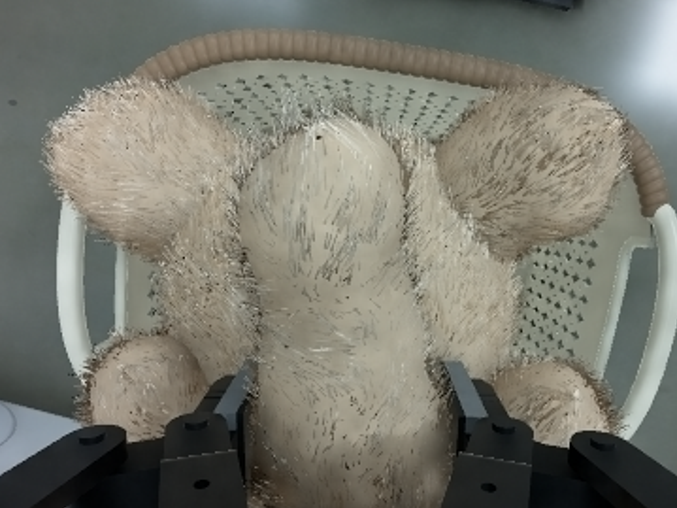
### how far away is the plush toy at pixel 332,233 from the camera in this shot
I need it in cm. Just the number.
9.0

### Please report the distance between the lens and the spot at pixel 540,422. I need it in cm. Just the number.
15.5

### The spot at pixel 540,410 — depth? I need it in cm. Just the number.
15.7

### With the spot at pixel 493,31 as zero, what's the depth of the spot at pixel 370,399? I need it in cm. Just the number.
-29.7

